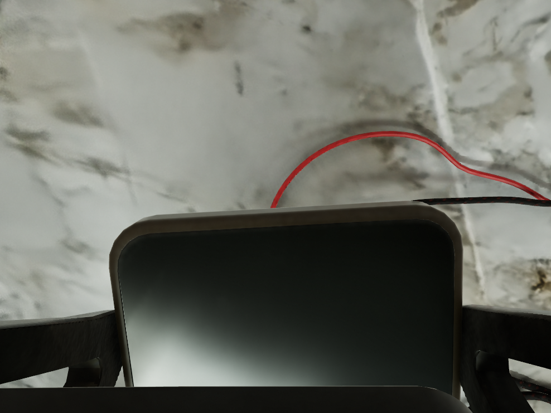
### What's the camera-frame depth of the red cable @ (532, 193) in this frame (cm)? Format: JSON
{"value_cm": 20.9}

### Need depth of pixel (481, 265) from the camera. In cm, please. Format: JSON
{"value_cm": 23.1}

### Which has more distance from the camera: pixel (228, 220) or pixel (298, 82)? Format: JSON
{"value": "pixel (298, 82)"}

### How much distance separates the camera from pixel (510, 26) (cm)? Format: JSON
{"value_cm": 20.5}

